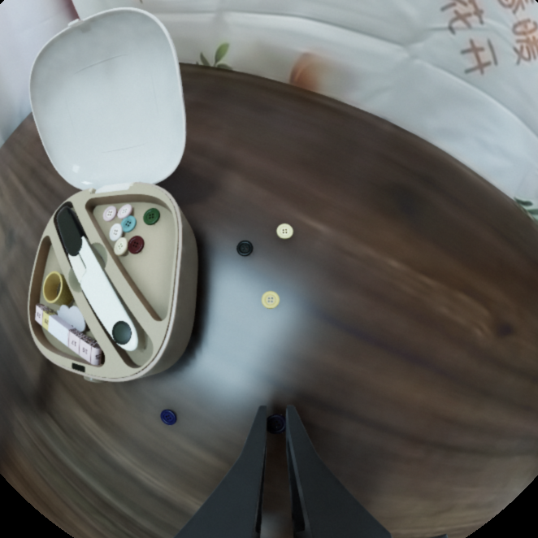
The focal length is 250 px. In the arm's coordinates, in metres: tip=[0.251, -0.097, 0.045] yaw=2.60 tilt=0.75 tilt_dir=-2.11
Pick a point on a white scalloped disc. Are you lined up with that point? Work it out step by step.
White scalloped disc: pixel (77, 317)
Going straight down, the gripper lands at: (274, 396)
Offset right in the picture ~ -0.110 m
Offset up in the picture ~ 0.036 m
Picture right, in the arm's axes = (cos(yaw), sin(yaw)) = (cos(2.60), sin(2.60)) = (-0.857, 0.516)
Picture up, in the arm's axes = (-sin(yaw), cos(yaw)) = (-0.516, -0.857)
Move = offset right * picture right + offset up * picture up = -0.110 * (-0.857, 0.516) + 0.036 * (-0.516, -0.857) = (0.076, -0.088) m
Target = tip + move = (0.251, -0.097) + (0.076, -0.088) = (0.327, -0.185) m
Length of the move = sqrt(0.076**2 + (-0.088)**2) = 0.116 m
Lined up (within 0.02 m)? 0.116 >= 0.02, so no
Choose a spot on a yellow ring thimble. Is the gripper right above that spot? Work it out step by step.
Yellow ring thimble: pixel (53, 279)
Going straight down, the gripper lands at: (274, 396)
Offset right in the picture ~ -0.139 m
Offset up in the picture ~ 0.056 m
Picture right, in the arm's axes = (cos(yaw), sin(yaw)) = (cos(2.60), sin(2.60)) = (-0.857, 0.516)
Picture up, in the arm's axes = (-sin(yaw), cos(yaw)) = (-0.516, -0.857)
Move = offset right * picture right + offset up * picture up = -0.139 * (-0.857, 0.516) + 0.056 * (-0.516, -0.857) = (0.090, -0.120) m
Target = tip + move = (0.251, -0.097) + (0.090, -0.120) = (0.341, -0.217) m
Length of the move = sqrt(0.090**2 + (-0.120)**2) = 0.150 m
Lined up (within 0.02 m)? 0.150 >= 0.02, so no
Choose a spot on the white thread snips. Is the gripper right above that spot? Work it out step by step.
White thread snips: pixel (101, 297)
Going straight down, the gripper lands at: (274, 396)
Offset right in the picture ~ -0.092 m
Offset up in the picture ~ 0.050 m
Picture right, in the arm's axes = (cos(yaw), sin(yaw)) = (cos(2.60), sin(2.60)) = (-0.857, 0.516)
Picture up, in the arm's axes = (-sin(yaw), cos(yaw)) = (-0.516, -0.857)
Move = offset right * picture right + offset up * picture up = -0.092 * (-0.857, 0.516) + 0.050 * (-0.516, -0.857) = (0.053, -0.090) m
Target = tip + move = (0.251, -0.097) + (0.053, -0.090) = (0.304, -0.187) m
Length of the move = sqrt(0.053**2 + (-0.090)**2) = 0.104 m
Lined up (within 0.02 m)? 0.104 >= 0.02, so no
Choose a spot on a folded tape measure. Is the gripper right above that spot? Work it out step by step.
Folded tape measure: pixel (79, 345)
Going straight down, the gripper lands at: (274, 396)
Offset right in the picture ~ -0.106 m
Offset up in the picture ~ 0.021 m
Picture right, in the arm's axes = (cos(yaw), sin(yaw)) = (cos(2.60), sin(2.60)) = (-0.857, 0.516)
Picture up, in the arm's axes = (-sin(yaw), cos(yaw)) = (-0.516, -0.857)
Move = offset right * picture right + offset up * picture up = -0.106 * (-0.857, 0.516) + 0.021 * (-0.516, -0.857) = (0.080, -0.073) m
Target = tip + move = (0.251, -0.097) + (0.080, -0.073) = (0.331, -0.170) m
Length of the move = sqrt(0.080**2 + (-0.073)**2) = 0.108 m
Lined up (within 0.02 m)? 0.108 >= 0.02, so no
